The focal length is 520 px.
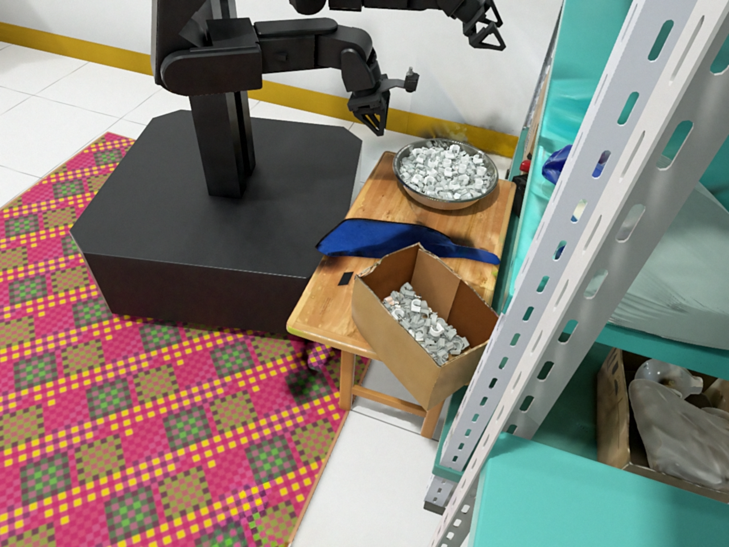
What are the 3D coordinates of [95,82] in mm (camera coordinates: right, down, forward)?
(-1089, -771, 2089)

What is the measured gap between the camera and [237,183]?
3.989 feet

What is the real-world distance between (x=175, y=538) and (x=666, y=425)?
0.893 m

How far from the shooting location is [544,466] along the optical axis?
442 millimetres

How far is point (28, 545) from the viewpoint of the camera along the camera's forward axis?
36.93 inches

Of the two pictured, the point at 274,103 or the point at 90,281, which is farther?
the point at 274,103

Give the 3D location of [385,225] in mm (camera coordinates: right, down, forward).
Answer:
(46, -105, 1121)

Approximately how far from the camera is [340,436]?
3.679 feet

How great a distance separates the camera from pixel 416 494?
3.429ft

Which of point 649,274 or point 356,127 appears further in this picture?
point 356,127

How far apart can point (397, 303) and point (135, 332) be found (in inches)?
27.87

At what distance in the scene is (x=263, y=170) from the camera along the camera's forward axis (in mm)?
1335

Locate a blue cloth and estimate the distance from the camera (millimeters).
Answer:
[375, 236], 1093 millimeters

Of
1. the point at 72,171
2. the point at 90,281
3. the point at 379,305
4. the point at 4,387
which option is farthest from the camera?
the point at 72,171

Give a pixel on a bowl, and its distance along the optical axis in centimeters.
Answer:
(423, 199), 115.1 centimeters

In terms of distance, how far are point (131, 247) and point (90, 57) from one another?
59.84 inches

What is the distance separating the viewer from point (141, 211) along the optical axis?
120.0 centimetres

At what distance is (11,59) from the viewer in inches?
85.87

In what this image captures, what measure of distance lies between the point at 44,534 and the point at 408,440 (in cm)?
71.6
